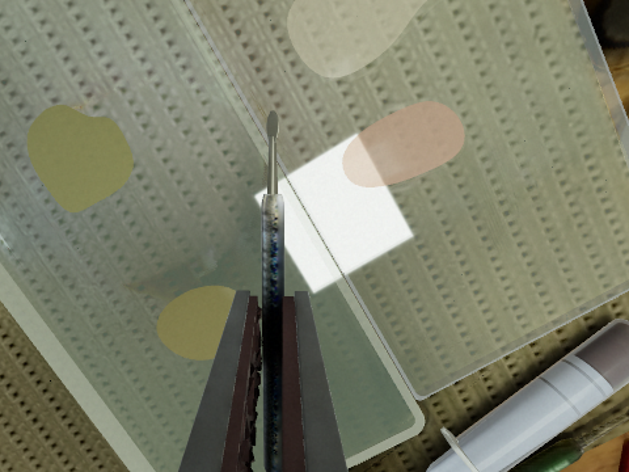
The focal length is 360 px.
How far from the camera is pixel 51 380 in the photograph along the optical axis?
116 millimetres

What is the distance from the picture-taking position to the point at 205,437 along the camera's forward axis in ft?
0.161

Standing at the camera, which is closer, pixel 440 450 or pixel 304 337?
pixel 304 337

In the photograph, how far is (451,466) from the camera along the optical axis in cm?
12.3

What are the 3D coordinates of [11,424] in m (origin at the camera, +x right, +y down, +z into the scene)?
(-0.109, 0.067, 0.118)

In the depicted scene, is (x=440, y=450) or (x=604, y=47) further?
(x=440, y=450)

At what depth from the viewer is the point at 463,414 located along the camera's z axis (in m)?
0.134

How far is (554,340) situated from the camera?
13.2cm

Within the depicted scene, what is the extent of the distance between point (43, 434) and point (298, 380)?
0.121 meters

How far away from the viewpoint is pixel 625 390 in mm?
138

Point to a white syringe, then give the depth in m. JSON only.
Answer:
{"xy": [592, 383], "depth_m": 0.118}

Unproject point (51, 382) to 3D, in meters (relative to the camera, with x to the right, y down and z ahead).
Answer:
(-0.093, 0.051, 0.117)

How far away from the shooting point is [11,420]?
11.7cm

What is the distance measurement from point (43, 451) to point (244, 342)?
0.376 ft

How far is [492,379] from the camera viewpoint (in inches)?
5.22

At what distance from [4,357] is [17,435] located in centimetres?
3.1

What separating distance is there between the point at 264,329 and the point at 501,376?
9.3cm

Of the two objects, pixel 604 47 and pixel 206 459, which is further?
pixel 604 47
